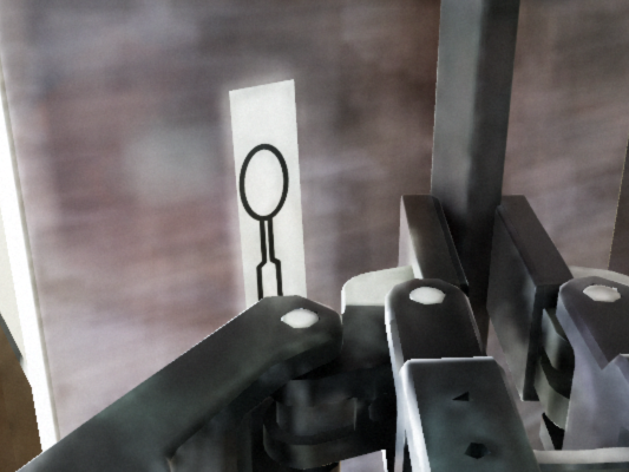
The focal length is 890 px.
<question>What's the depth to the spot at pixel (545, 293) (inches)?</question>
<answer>Approximately 5.3 in</answer>
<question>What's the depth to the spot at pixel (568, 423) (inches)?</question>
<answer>Approximately 4.9 in</answer>
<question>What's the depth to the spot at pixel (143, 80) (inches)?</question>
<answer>Approximately 6.1 in</answer>
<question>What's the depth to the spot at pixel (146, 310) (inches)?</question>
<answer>Approximately 6.8 in</answer>
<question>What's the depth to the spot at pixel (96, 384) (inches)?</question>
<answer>Approximately 6.9 in</answer>
